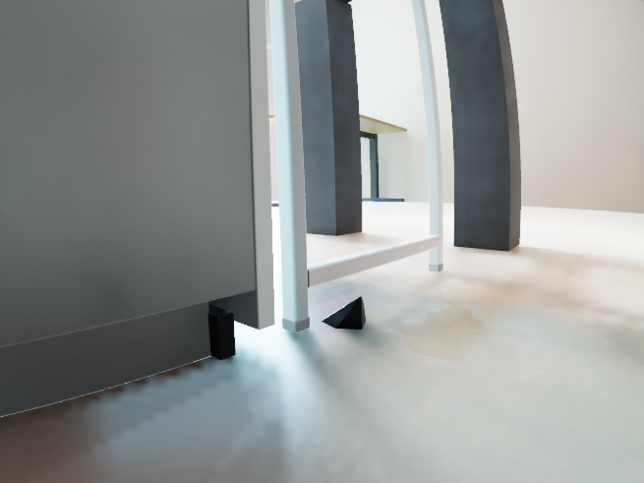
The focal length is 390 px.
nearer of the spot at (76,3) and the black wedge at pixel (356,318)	spot at (76,3)
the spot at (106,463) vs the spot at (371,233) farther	spot at (371,233)
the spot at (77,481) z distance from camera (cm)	15
